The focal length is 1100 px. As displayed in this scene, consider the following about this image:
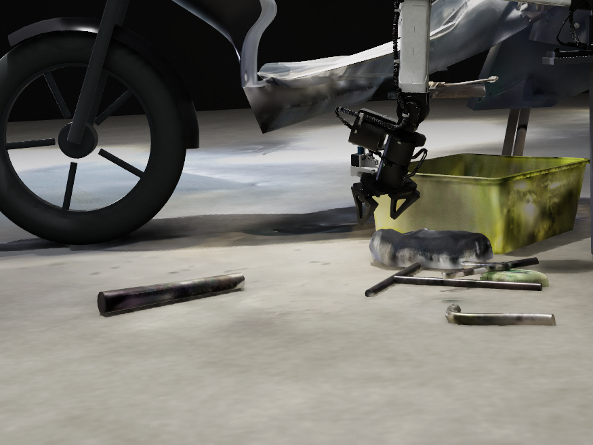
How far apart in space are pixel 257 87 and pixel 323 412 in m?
1.222

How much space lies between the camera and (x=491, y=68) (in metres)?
2.550

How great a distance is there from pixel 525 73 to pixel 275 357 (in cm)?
124.5

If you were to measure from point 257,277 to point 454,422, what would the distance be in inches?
36.49

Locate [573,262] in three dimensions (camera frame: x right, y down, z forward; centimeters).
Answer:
(53.1, 7.7, 210.1)

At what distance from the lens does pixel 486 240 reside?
2135 millimetres

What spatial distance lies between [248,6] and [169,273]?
617 mm

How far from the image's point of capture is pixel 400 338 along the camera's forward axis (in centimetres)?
164.1

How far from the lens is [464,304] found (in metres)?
1.828

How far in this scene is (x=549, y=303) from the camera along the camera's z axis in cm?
179.6

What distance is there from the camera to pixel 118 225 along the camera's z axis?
2.589 metres

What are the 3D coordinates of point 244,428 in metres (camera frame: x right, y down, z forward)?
(-0.061, 0.242, 1.299)

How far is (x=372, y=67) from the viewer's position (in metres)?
2.426

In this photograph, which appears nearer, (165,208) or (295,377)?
(295,377)

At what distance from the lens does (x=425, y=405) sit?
1.334 m

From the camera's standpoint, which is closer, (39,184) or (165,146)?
(165,146)

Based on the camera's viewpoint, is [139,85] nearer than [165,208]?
Yes
